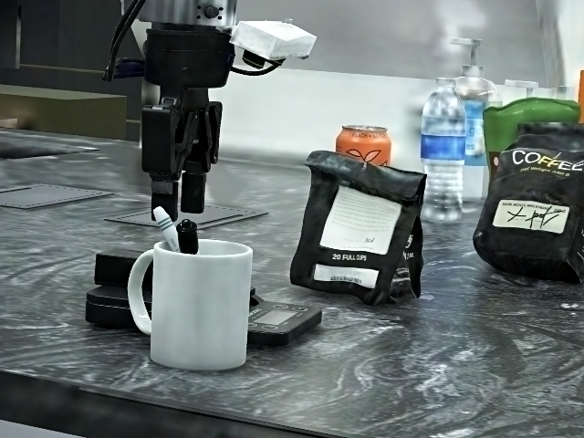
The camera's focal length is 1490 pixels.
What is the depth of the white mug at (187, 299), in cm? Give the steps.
Actual size: about 9.5 cm
Opposite edges: (183, 370), (191, 254)
Size in the image = sqrt((191 - 183)^2 + (370 - 254)^2) = 116 px
Distance from the camera = focal length * actual size / size in the image = 1490 * 9.5 / 116 = 122.0 cm
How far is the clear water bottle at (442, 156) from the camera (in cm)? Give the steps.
Actual size: about 18.7 cm
Opposite edges: (440, 219), (445, 87)
Size in the image = sqrt((445 - 440)^2 + (219 - 87)^2) = 132 px
Distance from the camera = focal length * actual size / size in the image = 1490 * 18.7 / 132 = 211.1 cm
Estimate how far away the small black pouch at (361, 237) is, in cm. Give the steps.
Actual size: about 14.1 cm
Opposite edges: (353, 296), (371, 164)
Size in the image = sqrt((371 - 353)^2 + (296 - 164)^2) = 133 px
Distance from the camera = focal length * actual size / size in the image = 1490 * 14.1 / 133 = 158.0 cm
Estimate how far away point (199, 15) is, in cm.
130.7
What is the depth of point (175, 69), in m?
1.317
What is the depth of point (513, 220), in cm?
172.4
